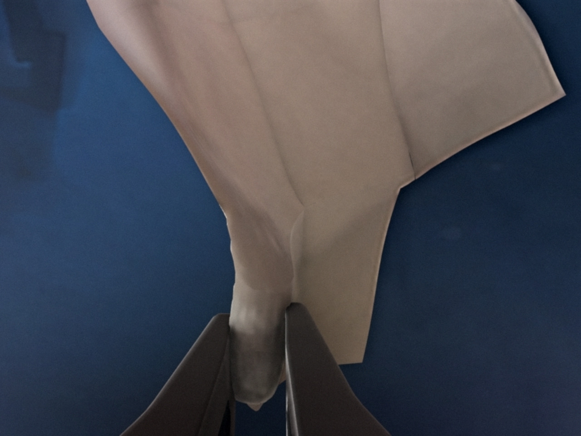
> Note to self: check how much farther point column 307, row 20 is from the camera than point column 267, row 359. Measure in centimetres. Digits only.
5.2
> Tell me how far into the scene point column 330, row 138 sits, measured from the camera. Measure in centimetres. Digits only.
16.2
> I need to know: is point column 377, row 210 nearer the camera than point column 205, row 27 is? Reply YES or NO.
NO
> Compare the depth of point column 255, row 300 and point column 371, row 199; which is closer to the camera?
point column 255, row 300
> How distant is point column 267, row 359 from point column 377, row 210 in centimetres? Digits only.
7.1
> how far is it point column 330, row 138 to point column 307, row 20
Measure in centimetres. Digits only.
2.9
